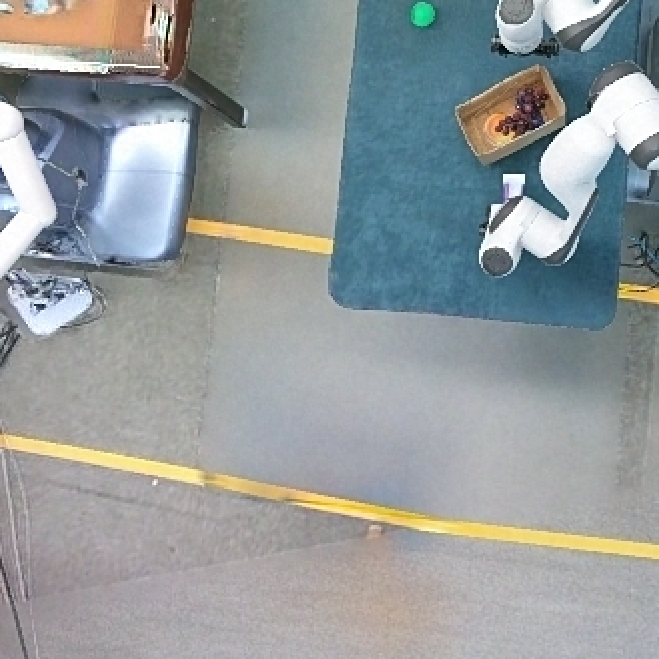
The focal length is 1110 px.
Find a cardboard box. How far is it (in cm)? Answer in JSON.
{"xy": [507, 95], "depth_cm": 274.9}
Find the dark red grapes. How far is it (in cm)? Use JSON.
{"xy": [535, 105], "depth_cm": 268.2}
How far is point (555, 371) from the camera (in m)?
3.43
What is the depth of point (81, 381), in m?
3.74
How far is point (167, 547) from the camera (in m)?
3.63
